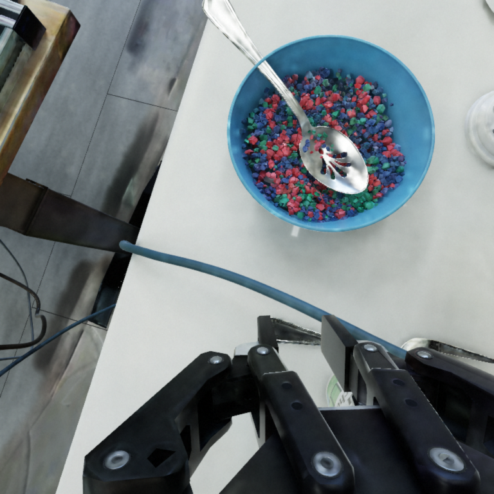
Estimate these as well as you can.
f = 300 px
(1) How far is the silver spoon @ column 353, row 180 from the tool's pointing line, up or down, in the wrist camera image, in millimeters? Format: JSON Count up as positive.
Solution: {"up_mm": 89}
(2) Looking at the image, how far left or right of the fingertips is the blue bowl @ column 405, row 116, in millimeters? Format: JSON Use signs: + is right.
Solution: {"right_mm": 125}
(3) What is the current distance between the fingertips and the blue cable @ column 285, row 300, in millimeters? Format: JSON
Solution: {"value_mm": 61}
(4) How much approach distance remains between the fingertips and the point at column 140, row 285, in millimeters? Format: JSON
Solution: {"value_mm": 156}
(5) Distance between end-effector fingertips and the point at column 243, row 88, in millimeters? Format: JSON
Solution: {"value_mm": 216}
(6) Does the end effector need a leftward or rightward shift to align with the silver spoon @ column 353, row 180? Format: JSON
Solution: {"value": "right"}
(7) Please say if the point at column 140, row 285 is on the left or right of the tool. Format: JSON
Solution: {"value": "left"}
